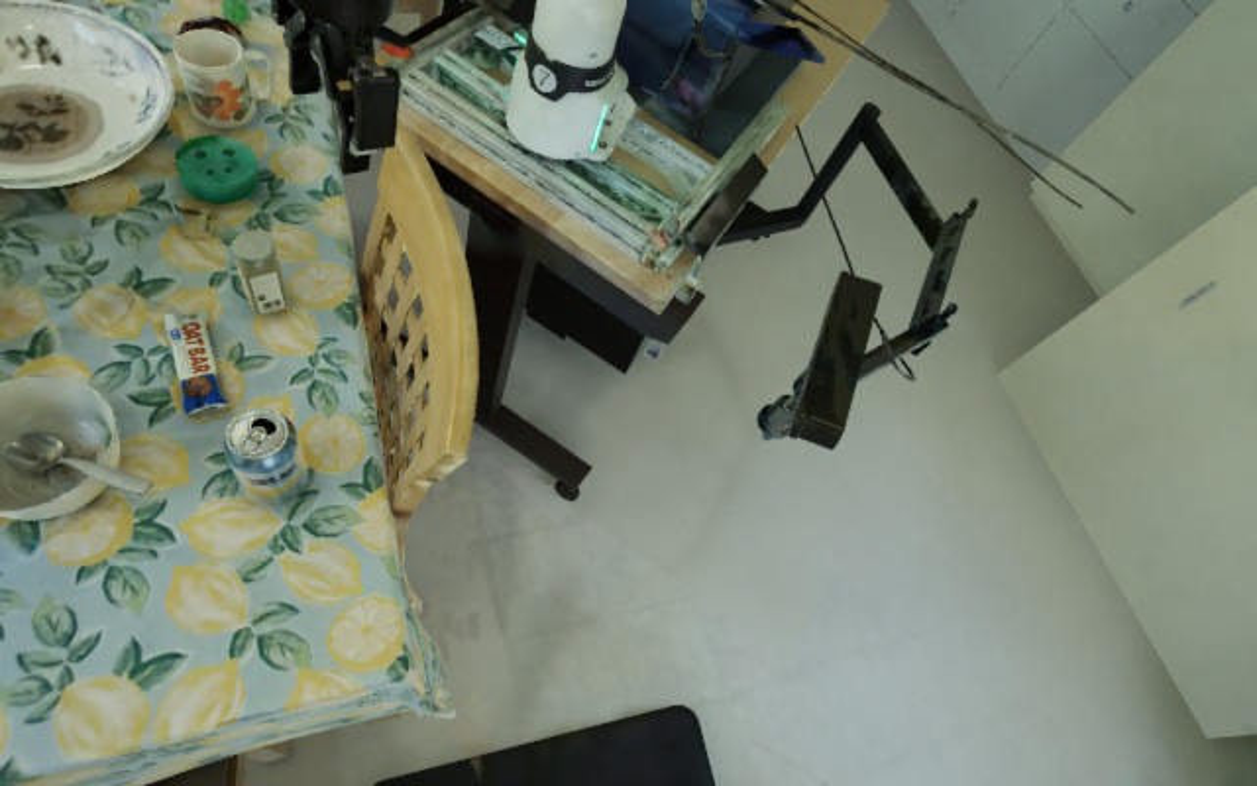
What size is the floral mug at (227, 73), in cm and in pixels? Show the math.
Real size: about 11.6 cm
Edges: (184, 87), (269, 61)
Size in pixels = sqrt((269 - 184)^2 + (87 - 61)^2) = 89 px
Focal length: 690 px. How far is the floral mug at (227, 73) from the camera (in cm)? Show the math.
Depth = focal length * real size / size in pixels = 690 * 11.6 / 89 = 89.9 cm
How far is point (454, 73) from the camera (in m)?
1.057
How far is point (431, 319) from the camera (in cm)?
77.9
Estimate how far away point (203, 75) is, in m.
0.919
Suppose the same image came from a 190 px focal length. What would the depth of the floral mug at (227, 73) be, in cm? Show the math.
Depth = focal length * real size / size in pixels = 190 * 11.6 / 89 = 24.8 cm
